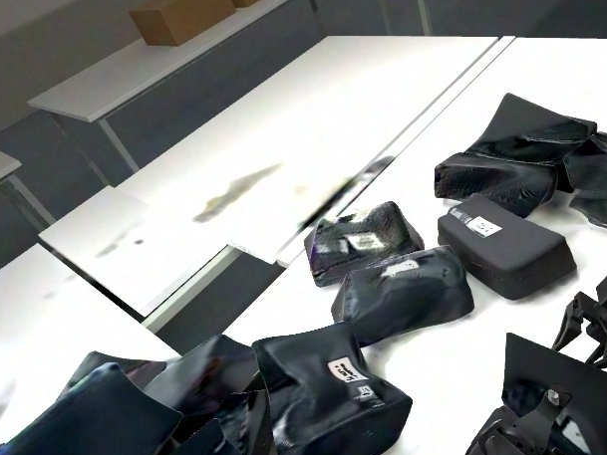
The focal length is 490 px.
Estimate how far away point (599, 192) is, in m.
1.029
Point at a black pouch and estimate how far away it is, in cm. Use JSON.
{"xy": [398, 287], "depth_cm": 96.9}
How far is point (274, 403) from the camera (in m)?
0.816
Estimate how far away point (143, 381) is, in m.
1.071
